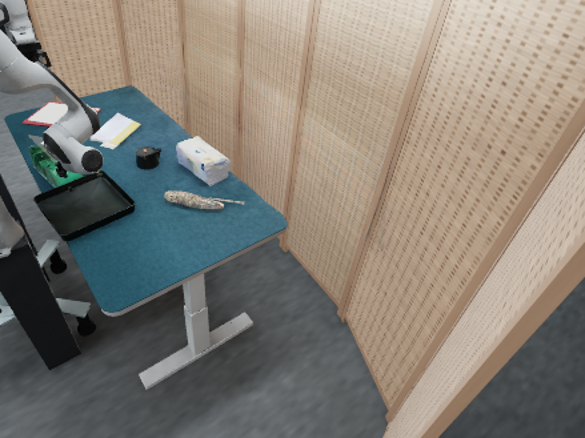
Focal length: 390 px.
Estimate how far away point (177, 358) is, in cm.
174.2
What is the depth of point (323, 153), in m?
1.673
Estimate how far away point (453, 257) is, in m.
1.099
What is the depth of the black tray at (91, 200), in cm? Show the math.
Actual size ≈ 27.6 cm
Edge pixels: (48, 220), (121, 187)
Size in the image = sqrt((121 - 48)^2 + (220 - 187)^2) = 80 px
Depth = focal length * actual size / size in the image = 390 * 27.6 / 80 = 134.6 cm
